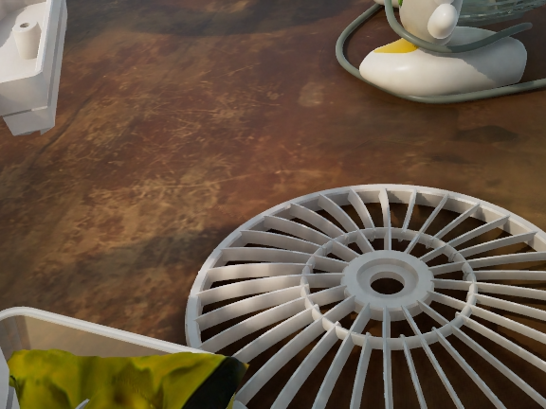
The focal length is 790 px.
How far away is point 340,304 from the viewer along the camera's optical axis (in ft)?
1.147

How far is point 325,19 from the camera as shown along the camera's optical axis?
662mm

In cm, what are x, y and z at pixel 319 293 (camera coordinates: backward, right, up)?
(-35.7, 2.1, -4.0)

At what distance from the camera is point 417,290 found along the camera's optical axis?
0.354 meters

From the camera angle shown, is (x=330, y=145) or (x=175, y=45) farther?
(x=175, y=45)

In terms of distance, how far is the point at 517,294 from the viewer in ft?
1.178

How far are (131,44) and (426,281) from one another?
38.4 centimetres

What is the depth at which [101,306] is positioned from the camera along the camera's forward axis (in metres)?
0.391

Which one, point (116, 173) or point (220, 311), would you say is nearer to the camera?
point (220, 311)

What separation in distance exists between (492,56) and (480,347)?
0.261 metres

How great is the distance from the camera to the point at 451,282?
1.172 ft

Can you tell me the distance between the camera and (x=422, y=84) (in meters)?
0.524

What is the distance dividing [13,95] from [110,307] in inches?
8.23

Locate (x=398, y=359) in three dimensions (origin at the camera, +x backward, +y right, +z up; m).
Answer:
(-0.350, 0.055, -0.068)

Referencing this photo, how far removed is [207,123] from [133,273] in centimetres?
15.5

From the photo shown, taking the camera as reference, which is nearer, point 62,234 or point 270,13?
point 62,234

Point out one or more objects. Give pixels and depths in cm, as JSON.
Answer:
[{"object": "grey cord", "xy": [354, 70], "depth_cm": 56.8}]

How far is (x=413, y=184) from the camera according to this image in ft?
1.505
